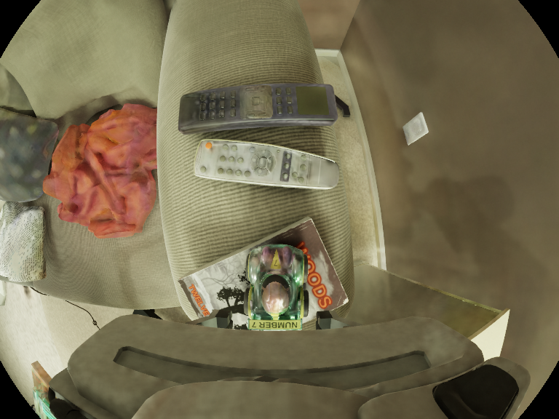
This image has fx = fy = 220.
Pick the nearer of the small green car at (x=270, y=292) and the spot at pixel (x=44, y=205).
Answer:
the small green car at (x=270, y=292)
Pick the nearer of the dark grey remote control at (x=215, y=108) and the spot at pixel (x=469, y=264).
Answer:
the dark grey remote control at (x=215, y=108)
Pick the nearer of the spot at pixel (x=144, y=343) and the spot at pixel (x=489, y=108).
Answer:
the spot at pixel (x=144, y=343)
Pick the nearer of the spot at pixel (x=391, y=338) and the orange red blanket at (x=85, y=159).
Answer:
the spot at pixel (x=391, y=338)
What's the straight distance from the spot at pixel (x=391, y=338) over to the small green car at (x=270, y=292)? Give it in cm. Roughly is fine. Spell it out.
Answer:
eleven centimetres
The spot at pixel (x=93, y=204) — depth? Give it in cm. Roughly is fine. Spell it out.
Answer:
forty centimetres
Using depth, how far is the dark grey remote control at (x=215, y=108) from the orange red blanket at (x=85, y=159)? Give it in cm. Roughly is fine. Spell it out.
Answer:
forty-five centimetres
